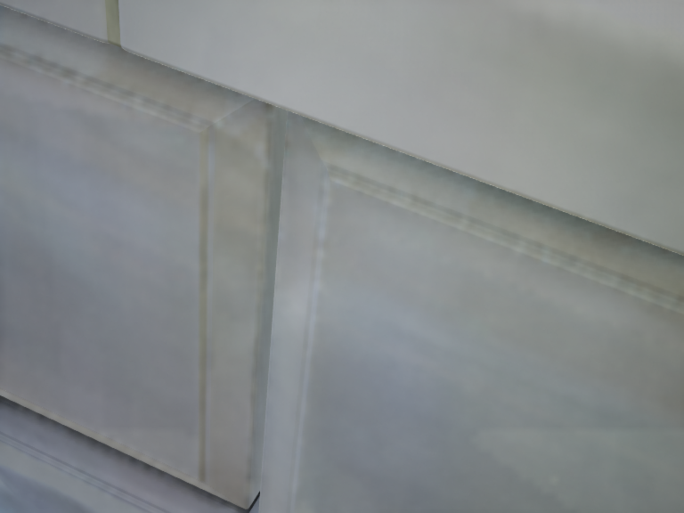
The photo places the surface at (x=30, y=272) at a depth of twenty-nine centimetres.
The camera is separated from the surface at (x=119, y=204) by twenty-six centimetres.
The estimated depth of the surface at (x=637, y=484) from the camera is twenty-five centimetres.
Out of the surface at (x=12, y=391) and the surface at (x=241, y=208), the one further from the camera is the surface at (x=12, y=391).
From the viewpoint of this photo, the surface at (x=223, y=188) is twenty-five centimetres away.
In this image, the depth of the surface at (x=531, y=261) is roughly twenty-two centimetres.
